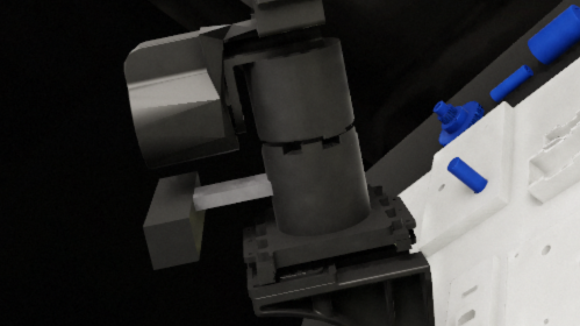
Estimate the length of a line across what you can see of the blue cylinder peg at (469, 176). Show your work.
True size ≈ 3.9 cm
Edge pixels: (450, 161), (483, 188)
Size in pixels = √((483 − 450)² + (188 − 161)²) = 43 px
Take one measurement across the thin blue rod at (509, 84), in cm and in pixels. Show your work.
True size ≈ 5.1 cm
Edge pixels: (492, 98), (530, 68)
Size in pixels = √((530 − 492)² + (98 − 68)²) = 48 px
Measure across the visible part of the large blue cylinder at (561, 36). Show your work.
True size ≈ 3.3 cm
Edge pixels: (550, 22), (570, 47)
Size in pixels = √((570 − 550)² + (47 − 22)²) = 32 px
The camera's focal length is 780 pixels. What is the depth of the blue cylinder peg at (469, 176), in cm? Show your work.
Depth = focal length × true size ÷ size in pixels = 780 × 3.9 ÷ 43 = 70.7 cm
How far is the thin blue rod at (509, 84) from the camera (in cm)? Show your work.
Depth = focal length × true size ÷ size in pixels = 780 × 5.1 ÷ 48 = 82.9 cm
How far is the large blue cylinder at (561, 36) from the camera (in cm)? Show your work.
Depth = focal length × true size ÷ size in pixels = 780 × 3.3 ÷ 32 = 80.4 cm
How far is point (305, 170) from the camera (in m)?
0.431
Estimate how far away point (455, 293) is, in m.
0.648
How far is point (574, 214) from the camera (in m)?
0.579
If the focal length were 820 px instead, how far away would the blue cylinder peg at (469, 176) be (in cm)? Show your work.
Depth = focal length × true size ÷ size in pixels = 820 × 3.9 ÷ 43 = 74.4 cm
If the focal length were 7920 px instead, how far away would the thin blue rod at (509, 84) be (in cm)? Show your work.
Depth = focal length × true size ÷ size in pixels = 7920 × 5.1 ÷ 48 = 841.5 cm
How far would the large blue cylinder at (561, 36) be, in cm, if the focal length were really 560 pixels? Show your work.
Depth = focal length × true size ÷ size in pixels = 560 × 3.3 ÷ 32 = 57.8 cm
